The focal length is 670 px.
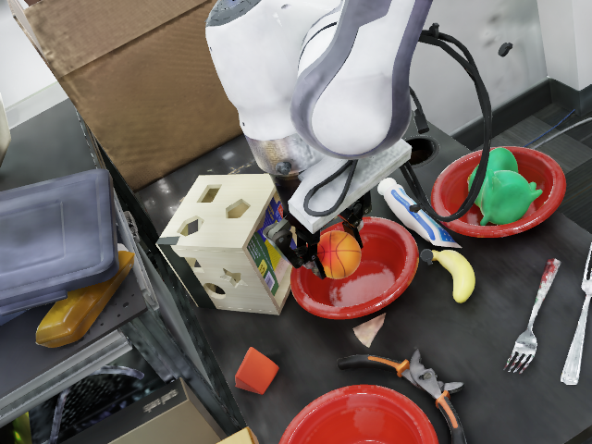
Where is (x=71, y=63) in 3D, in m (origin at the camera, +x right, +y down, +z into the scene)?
(-0.373, -0.264, 1.106)

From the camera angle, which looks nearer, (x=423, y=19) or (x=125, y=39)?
(x=423, y=19)

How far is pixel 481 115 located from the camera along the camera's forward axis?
2.13 meters

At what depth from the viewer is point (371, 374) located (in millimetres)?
811

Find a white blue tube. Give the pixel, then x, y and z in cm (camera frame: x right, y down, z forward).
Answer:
[426, 225], at (18.0, 0.4, 91.4)

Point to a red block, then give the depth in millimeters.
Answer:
(256, 364), 842 millimeters

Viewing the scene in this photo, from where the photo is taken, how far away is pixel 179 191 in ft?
4.09

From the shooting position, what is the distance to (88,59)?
111.5cm

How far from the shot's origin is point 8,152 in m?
1.44

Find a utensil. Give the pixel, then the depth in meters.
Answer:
(525,339), 0.767 meters

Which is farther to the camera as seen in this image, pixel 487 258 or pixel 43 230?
pixel 43 230

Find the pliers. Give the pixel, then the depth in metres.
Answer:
(405, 369), 0.789 metres

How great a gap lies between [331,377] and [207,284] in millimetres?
272

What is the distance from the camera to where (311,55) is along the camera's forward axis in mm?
554

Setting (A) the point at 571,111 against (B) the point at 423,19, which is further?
(A) the point at 571,111

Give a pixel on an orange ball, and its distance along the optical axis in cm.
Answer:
(332, 247), 78.9 cm

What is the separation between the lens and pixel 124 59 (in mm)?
1148

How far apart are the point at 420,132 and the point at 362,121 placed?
0.575ft

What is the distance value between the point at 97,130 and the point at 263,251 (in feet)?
1.53

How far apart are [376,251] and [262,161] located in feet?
1.02

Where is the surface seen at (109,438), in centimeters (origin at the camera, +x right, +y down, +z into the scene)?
(-27.1, 31.6, 96.9)

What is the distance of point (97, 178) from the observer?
1.16 m
